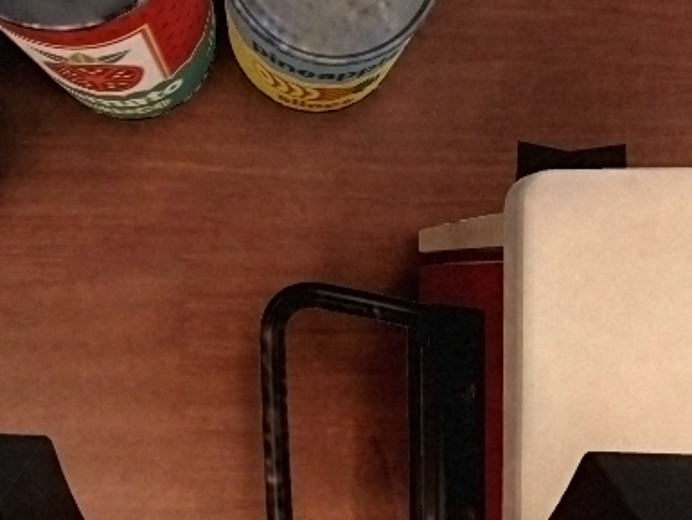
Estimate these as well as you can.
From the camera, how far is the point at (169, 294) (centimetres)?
20.7cm
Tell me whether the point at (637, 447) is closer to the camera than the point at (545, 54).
yes
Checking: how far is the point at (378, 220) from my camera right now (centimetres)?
22.0cm
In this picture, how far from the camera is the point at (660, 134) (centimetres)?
23.8cm
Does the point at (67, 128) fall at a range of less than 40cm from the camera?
yes
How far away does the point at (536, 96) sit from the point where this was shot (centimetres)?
23.0cm
